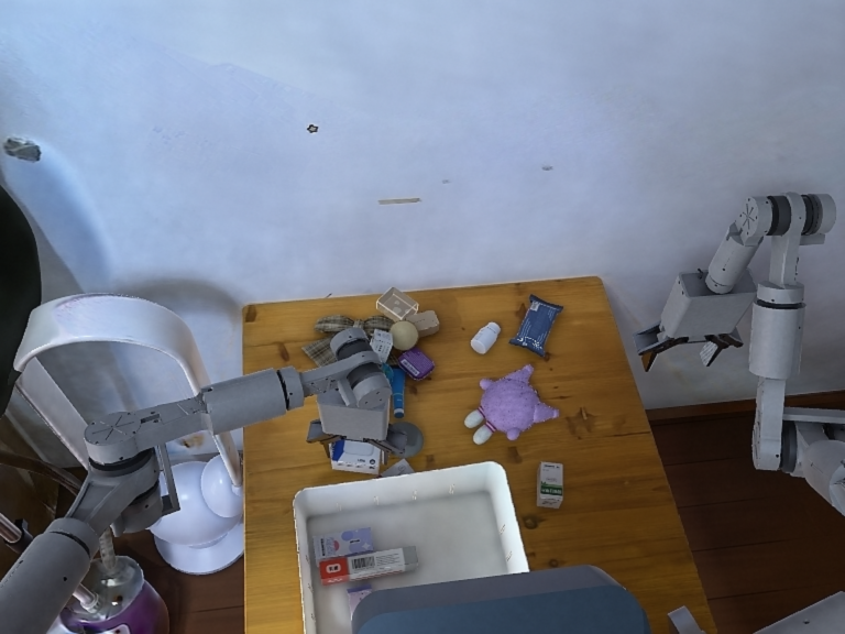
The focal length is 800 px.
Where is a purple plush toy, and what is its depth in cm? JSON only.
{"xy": [501, 412], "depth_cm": 128.0}
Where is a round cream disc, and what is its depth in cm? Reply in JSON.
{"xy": [403, 334], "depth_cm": 137.2}
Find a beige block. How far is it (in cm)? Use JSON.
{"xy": [425, 324], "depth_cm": 140.0}
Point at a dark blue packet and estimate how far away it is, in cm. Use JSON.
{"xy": [535, 327], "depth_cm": 140.2}
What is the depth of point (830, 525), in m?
1.918
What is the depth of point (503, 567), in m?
1.184
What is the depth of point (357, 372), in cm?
94.5
